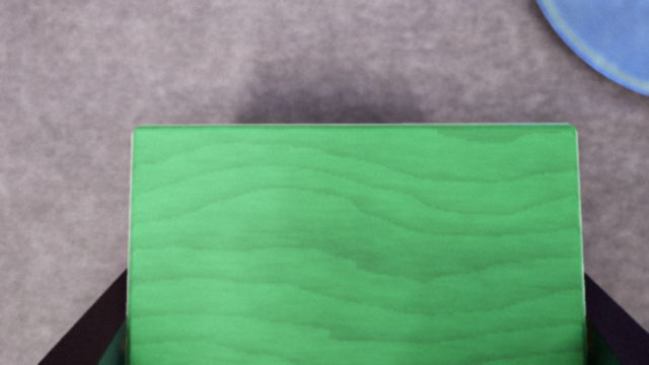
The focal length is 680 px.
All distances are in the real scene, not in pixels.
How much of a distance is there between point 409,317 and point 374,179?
0.072 feet

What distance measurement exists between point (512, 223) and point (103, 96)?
10.4 centimetres

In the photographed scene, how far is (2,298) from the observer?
6.30 inches

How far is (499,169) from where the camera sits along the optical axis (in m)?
0.108

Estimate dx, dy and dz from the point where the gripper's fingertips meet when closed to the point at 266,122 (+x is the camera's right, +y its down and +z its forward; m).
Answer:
(-0.019, -0.032, 0.036)

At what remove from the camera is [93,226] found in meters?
0.161

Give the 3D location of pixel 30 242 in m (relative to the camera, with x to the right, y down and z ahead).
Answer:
(-0.069, 0.014, 0.161)

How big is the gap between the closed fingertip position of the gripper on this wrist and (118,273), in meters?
0.063

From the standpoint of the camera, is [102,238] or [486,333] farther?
[102,238]

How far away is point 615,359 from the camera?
0.325 feet

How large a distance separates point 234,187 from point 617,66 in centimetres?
9.5

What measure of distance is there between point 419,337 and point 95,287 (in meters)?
0.087

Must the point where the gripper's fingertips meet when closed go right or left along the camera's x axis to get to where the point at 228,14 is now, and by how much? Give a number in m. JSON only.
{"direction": "left", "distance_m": 0.028}

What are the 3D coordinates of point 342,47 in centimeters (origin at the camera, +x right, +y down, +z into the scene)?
(0.4, -3.2, 16.2)

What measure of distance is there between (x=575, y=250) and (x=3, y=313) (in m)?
0.128

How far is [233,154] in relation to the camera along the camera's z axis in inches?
4.27

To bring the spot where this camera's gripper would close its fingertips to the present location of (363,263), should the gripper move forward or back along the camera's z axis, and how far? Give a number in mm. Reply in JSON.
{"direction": "back", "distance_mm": 19}

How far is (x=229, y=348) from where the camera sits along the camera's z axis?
0.344 feet

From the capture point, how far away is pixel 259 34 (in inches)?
6.44

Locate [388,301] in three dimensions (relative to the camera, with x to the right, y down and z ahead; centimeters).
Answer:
(1.0, 1.8, 10.6)

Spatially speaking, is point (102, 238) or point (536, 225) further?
point (102, 238)

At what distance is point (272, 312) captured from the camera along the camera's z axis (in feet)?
0.346

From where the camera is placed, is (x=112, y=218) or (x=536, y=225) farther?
(x=112, y=218)

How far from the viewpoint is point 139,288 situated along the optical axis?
0.106 meters
